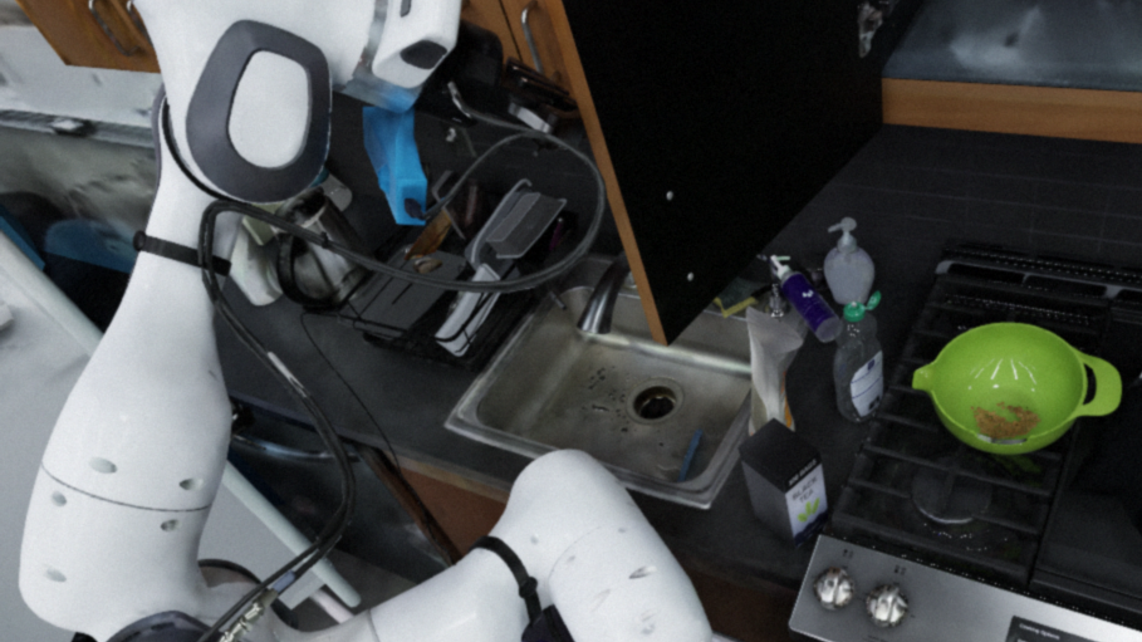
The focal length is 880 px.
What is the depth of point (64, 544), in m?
0.576
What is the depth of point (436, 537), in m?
1.969
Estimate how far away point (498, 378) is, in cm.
164.4
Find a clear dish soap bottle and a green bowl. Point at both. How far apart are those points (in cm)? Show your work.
Clear dish soap bottle: at (861, 397), depth ≈ 133.6 cm
Green bowl: at (1005, 352), depth ≈ 121.5 cm
Offset across the image ≈ 17.9 cm
Depth offset = 133.6 − 121.5 = 12.1 cm
Total distance = √(offset across the image² + depth offset²) = √(17.9² + 12.1²) = 21.6 cm
